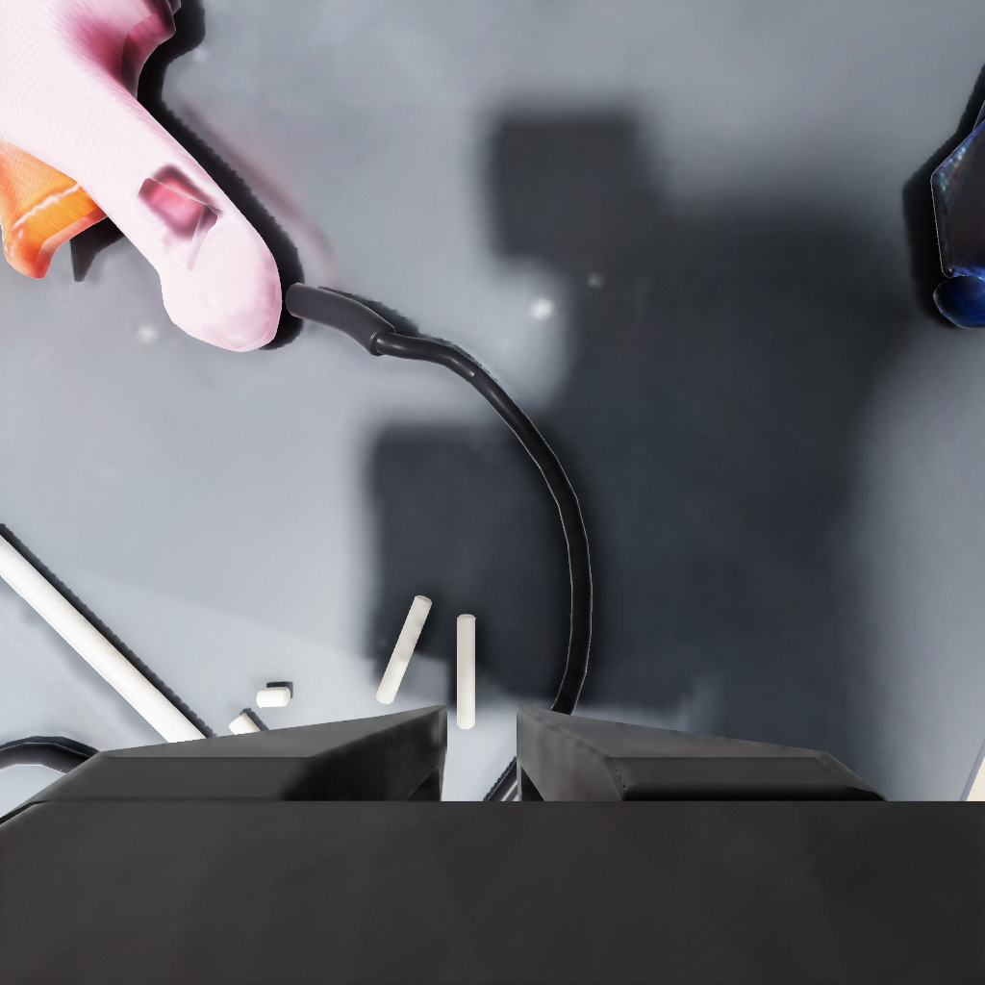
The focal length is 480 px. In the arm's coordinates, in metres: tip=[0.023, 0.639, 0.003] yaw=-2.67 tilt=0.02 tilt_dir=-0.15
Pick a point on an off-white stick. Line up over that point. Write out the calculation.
Off-white stick: pixel (412, 631)
Spot straight below the gripper: (484, 697)
Gap right in the image ≈ -0.019 m
Gap up in the image ≈ 0.018 m
Image right, in the arm's axes = (cos(yaw), sin(yaw)) = (cos(-2.67), sin(-2.67)) = (-0.891, -0.454)
Image up, in the arm's axes = (-sin(yaw), cos(yaw)) = (0.454, -0.891)
Move = gap right * image right + gap up * image up = -0.019 * (-0.891, -0.454) + 0.018 * (0.454, -0.891) = (0.025, -0.007) m
Goal = tip + move = (0.023, 0.639) + (0.025, -0.007) = (0.048, 0.632) m
Length of the move = sqrt(0.025^2 + (-0.007)^2) = 0.026 m
Lined up already (within 0.02 m)? 0.026 >= 0.02, so no
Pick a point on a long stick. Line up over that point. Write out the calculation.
Long stick: pixel (31, 593)
Spot straight below the gripper: (484, 697)
Gap right in the image ≈ -0.115 m
Gap up in the image ≈ 0.028 m
Image right, in the arm's axes = (cos(yaw), sin(yaw)) = (cos(-2.67), sin(-2.67)) = (-0.891, -0.454)
Image up, in the arm's axes = (-sin(yaw), cos(yaw)) = (0.454, -0.891)
Move = gap right * image right + gap up * image up = -0.115 * (-0.891, -0.454) + 0.028 * (0.454, -0.891) = (0.115, 0.027) m
Goal = tip + move = (0.023, 0.639) + (0.115, 0.027) = (0.138, 0.666) m
Length of the move = sqrt(0.115^2 + 0.027^2) = 0.118 m
Lined up already (within 0.02 m)? 0.118 >= 0.02, so no
